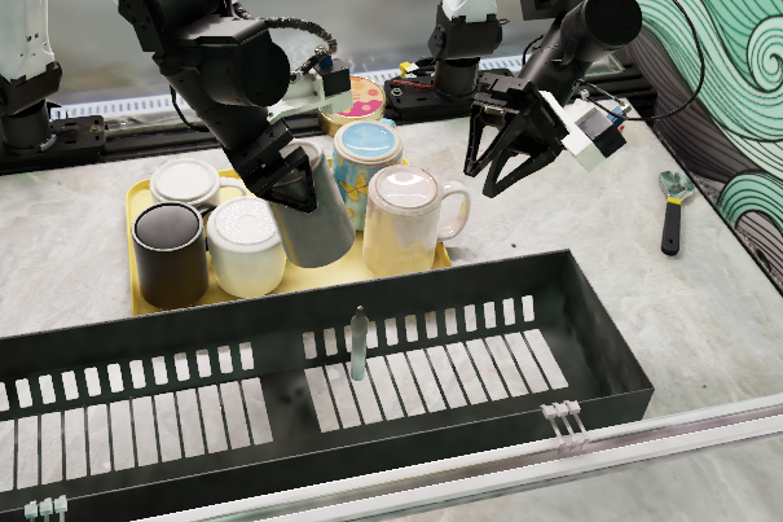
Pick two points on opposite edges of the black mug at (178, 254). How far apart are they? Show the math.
Actual size ≈ 8.1 cm
Edge pixels: (134, 253), (206, 256)
Size in pixels = √((206 − 134)² + (256 − 253)²) = 72 px
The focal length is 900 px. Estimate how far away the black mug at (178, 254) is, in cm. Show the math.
Depth = focal length × actual size / size in pixels = 900 × 8.1 / 72 = 101.2 cm
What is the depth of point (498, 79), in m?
0.883
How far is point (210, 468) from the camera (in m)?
0.528
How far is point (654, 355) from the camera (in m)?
0.996
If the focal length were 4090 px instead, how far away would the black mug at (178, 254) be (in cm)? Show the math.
Depth = focal length × actual size / size in pixels = 4090 × 8.1 / 72 = 460.1 cm
